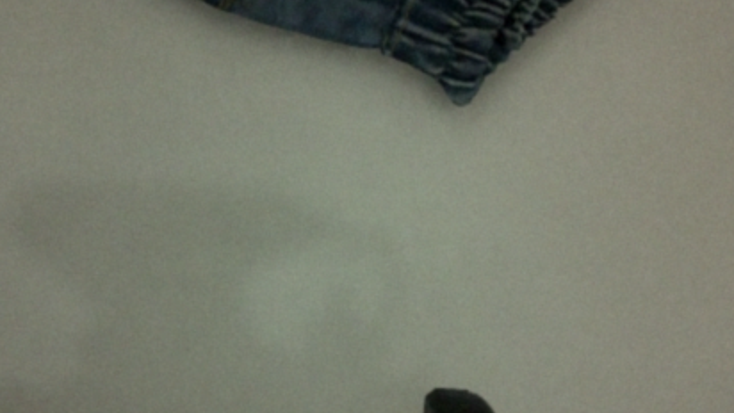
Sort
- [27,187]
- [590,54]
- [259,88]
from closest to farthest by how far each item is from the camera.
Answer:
[27,187]
[259,88]
[590,54]

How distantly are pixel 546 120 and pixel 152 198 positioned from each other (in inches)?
6.10

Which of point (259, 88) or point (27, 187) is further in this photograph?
point (259, 88)

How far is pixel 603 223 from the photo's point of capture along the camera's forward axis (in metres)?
0.398

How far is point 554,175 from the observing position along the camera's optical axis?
389 millimetres

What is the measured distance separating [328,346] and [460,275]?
0.193ft

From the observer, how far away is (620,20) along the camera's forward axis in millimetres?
394

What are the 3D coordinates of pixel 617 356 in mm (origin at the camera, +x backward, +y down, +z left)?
(-405, 62, -103)

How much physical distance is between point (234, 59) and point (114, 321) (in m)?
0.100

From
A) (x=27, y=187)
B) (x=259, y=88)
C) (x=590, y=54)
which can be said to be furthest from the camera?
(x=590, y=54)

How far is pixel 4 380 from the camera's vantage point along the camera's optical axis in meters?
0.323

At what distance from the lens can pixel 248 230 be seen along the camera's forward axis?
34.9cm

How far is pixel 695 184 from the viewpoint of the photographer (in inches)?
16.19

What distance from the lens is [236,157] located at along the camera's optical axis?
34.5cm

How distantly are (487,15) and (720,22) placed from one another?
118 millimetres

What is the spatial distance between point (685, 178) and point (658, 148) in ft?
0.060

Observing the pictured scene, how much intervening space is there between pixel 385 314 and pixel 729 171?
0.530 ft

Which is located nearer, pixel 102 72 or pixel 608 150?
pixel 102 72

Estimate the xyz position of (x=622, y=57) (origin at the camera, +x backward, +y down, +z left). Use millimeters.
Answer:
(-395, -59, -101)

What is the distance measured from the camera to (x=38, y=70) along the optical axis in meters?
0.321

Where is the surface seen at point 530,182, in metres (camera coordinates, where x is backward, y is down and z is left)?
(-0.385, -0.009, -0.063)

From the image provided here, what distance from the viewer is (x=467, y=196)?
377 millimetres

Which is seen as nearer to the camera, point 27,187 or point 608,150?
point 27,187
